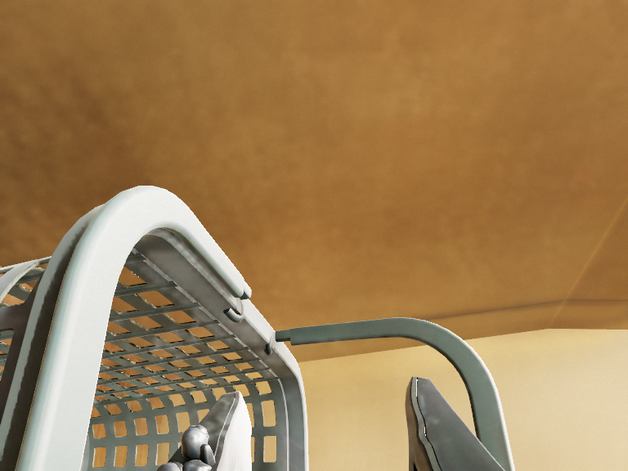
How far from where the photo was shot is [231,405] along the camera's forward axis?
0.089 meters

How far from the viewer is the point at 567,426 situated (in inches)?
26.37

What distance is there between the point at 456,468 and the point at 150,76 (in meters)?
0.303

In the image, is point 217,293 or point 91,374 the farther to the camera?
point 217,293

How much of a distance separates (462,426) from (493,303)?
0.609 metres

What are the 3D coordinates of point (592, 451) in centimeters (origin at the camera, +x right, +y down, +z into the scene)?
(37.6, 29.2, 65.2)

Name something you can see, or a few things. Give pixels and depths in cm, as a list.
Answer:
- grey plastic basket [194,277]: 26.3 cm

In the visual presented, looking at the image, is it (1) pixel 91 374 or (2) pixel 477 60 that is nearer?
(1) pixel 91 374

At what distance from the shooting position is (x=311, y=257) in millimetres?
507

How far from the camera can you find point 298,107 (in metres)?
0.338

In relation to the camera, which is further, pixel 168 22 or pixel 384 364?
pixel 384 364

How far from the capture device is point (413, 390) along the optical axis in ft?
0.285

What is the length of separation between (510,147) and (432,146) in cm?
6.6

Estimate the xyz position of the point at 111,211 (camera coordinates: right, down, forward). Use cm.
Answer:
(-6.8, -0.8, 16.3)

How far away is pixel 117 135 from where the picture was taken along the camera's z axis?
345mm

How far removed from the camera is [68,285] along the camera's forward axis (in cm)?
14.0

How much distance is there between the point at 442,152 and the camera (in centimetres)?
38.8

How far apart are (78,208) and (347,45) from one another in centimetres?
26.3
